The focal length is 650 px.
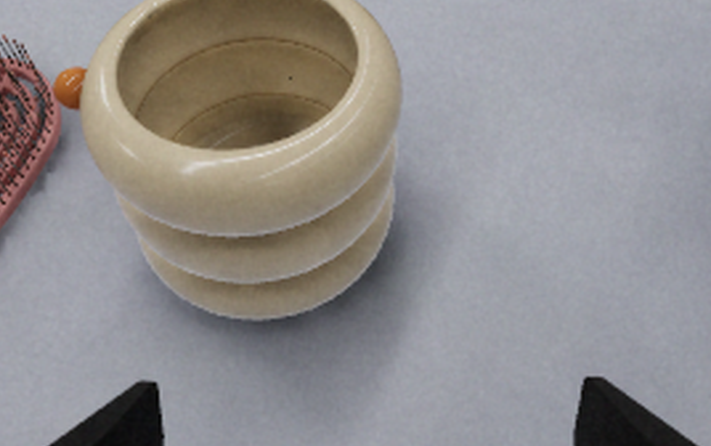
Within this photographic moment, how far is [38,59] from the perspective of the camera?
33.2 centimetres

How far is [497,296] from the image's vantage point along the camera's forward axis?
0.264 meters

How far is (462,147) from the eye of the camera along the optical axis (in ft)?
0.988

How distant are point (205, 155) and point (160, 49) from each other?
79 mm

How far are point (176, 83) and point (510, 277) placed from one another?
0.512 ft

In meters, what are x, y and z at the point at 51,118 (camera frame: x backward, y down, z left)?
(-0.297, -0.050, 0.139)

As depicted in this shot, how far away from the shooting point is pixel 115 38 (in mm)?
204

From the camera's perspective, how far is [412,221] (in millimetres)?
281

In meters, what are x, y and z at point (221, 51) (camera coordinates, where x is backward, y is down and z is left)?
(-0.256, -0.070, 0.054)

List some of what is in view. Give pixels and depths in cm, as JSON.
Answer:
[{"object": "cream ringed cup", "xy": [282, 73], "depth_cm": 27.2}]

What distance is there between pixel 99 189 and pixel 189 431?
0.378 feet

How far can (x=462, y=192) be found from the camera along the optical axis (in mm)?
288

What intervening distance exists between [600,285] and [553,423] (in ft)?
0.196

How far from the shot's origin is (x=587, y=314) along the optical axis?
0.851 ft

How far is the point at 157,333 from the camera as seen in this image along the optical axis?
25.7 centimetres
